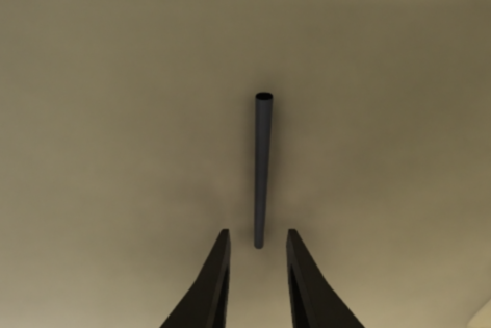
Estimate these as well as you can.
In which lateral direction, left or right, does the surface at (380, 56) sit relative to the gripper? right
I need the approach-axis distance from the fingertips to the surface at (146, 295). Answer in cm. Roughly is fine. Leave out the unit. 1
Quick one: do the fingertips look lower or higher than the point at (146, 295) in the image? higher
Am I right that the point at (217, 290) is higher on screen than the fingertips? no
